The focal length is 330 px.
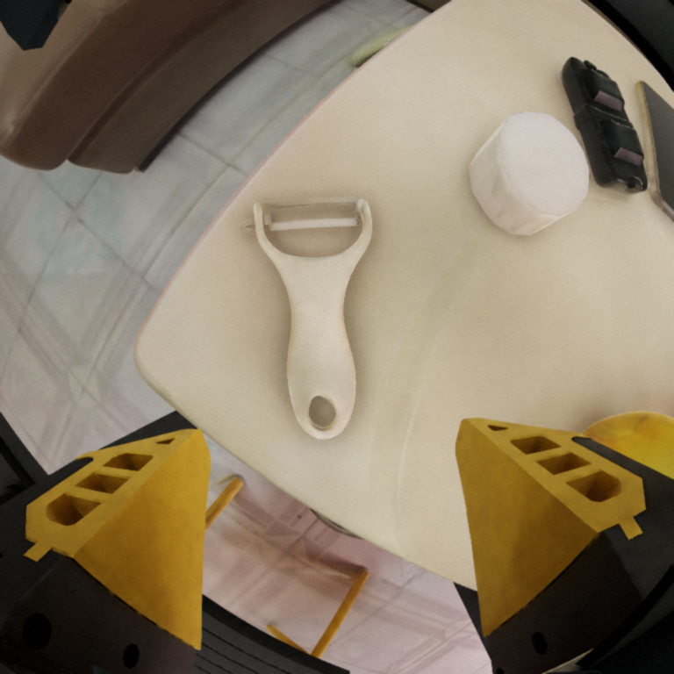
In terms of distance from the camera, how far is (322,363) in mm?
155

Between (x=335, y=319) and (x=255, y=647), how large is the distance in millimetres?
537

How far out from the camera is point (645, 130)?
0.536 feet

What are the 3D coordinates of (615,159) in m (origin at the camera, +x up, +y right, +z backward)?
(0.121, 0.190, -0.144)

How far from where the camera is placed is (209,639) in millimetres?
337

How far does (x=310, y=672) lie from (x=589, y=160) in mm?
738

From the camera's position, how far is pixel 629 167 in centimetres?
14.4

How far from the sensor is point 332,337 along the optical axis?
0.499ft

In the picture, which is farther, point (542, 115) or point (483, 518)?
point (542, 115)

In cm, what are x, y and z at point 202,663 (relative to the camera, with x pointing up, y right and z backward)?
(-57.3, -23.6, -33.8)

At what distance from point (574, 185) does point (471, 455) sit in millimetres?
153

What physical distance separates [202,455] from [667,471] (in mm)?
207

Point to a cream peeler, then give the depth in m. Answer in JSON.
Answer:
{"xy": [319, 329], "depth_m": 0.151}

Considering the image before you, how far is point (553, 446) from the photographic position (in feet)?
0.212

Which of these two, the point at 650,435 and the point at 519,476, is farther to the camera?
the point at 650,435

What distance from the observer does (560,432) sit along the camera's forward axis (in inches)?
2.72

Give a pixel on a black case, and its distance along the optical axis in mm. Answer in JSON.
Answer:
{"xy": [614, 144], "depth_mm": 139}

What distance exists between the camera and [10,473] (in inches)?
5.39
